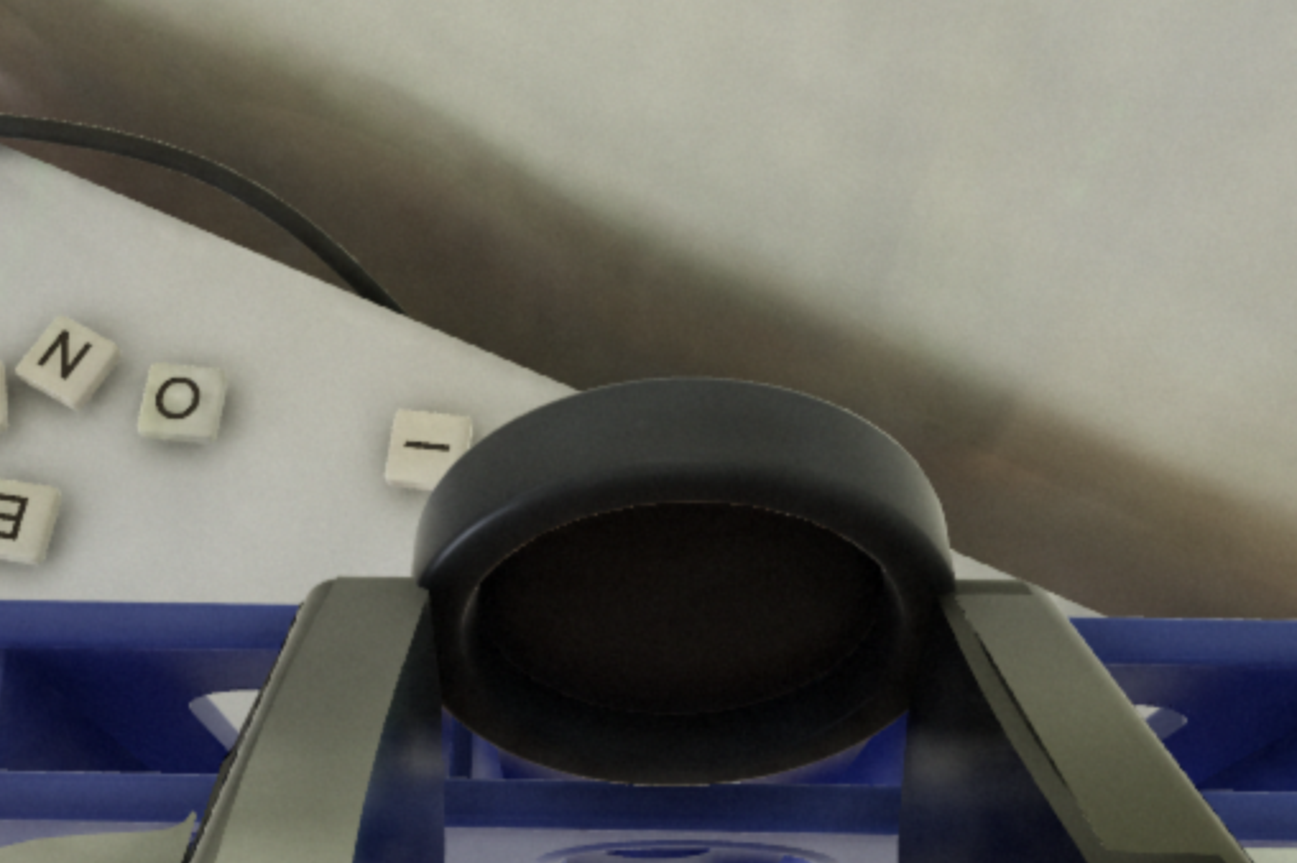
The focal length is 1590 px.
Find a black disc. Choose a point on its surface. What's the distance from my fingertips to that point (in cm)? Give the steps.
Where the fingertips would meet: at (677, 708), depth ≈ 9.6 cm
Black disc: at (642, 568), depth ≈ 9.1 cm
Forward = object depth - fingertip depth = 9.1 - 9.6 = -0.5 cm
Right of the fingertips ≈ -0.2 cm
Down from the fingertips ≈ -0.8 cm
Distance = √(forward² + right² + down²) = √((-0.5)² + (-0.2)² + (-0.8)²) = 1.0 cm
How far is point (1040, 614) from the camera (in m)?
0.085
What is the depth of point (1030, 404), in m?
0.415
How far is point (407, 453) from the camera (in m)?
0.383
